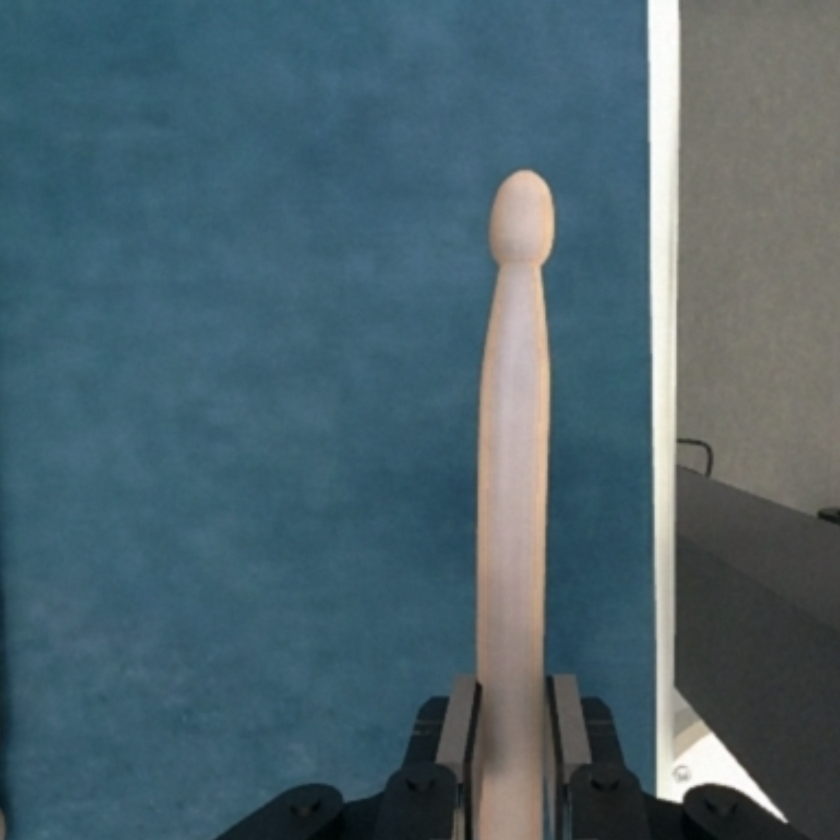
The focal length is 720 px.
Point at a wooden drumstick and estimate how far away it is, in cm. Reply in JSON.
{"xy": [500, 531], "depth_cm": 14.9}
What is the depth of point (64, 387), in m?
0.200
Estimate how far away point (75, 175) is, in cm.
19.6
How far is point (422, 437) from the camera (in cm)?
21.7
